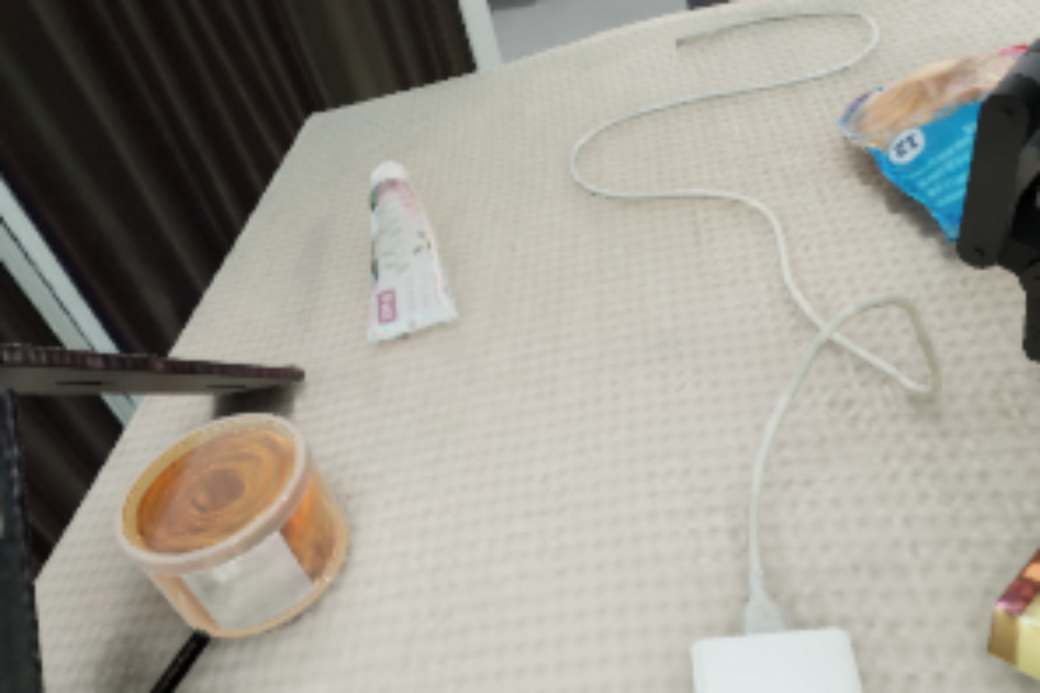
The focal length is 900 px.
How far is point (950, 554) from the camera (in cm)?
32.6
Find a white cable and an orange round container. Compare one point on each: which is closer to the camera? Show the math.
White cable: pixel (754, 488), depth ≈ 32.5 cm
Orange round container: pixel (281, 561), depth ≈ 37.6 cm
Compare the depths: 32.5 < 37.6
Answer: white cable
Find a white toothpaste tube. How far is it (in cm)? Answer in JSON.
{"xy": [414, 281], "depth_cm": 54.8}
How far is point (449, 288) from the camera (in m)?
0.54
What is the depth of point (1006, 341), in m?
0.39
